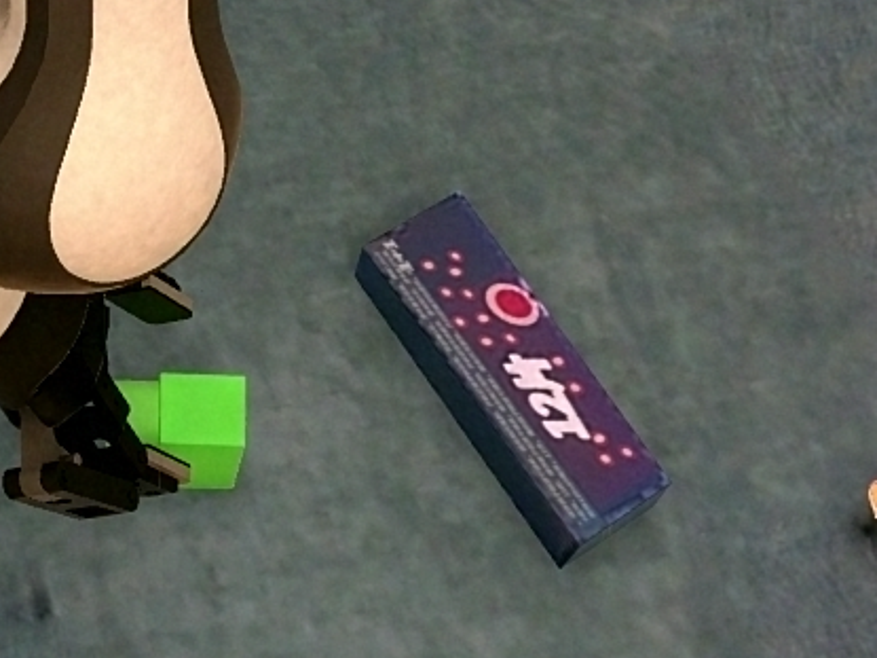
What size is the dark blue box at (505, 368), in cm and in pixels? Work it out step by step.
Real size: about 16.5 cm
Edges: (402, 222), (619, 530)
Size in pixels = sqrt((619 - 402)^2 + (530 - 222)^2) = 377 px
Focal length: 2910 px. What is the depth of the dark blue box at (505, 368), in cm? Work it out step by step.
Depth = focal length * real size / size in pixels = 2910 * 16.5 / 377 = 127.4 cm
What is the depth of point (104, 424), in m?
1.123
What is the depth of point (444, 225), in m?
1.278
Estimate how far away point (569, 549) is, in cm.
125.1
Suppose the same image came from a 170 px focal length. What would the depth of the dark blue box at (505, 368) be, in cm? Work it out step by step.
Depth = focal length * real size / size in pixels = 170 * 16.5 / 377 = 7.4 cm
